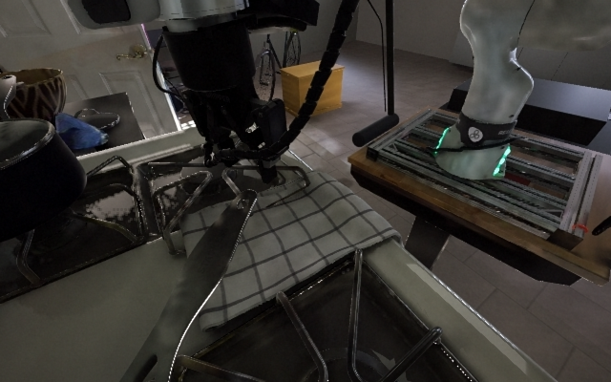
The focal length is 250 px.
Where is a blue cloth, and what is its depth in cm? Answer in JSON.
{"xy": [82, 138], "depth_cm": 83.6}
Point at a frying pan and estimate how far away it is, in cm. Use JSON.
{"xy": [210, 259], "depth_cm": 18.2}
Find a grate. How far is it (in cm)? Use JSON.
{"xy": [172, 248], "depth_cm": 30.3}
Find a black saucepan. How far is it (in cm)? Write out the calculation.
Location: (47, 188)
Endpoints: (12, 163), (52, 219)
Apparent size = √((52 − 12)² + (219 − 163)²) = 69 px
Real size ≈ 7.8 cm
Distance from the camera = focal length × real size / apparent size = 250 × 7.8 / 69 = 28.3 cm
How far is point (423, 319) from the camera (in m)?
0.25
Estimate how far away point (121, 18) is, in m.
0.18
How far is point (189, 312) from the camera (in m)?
0.16
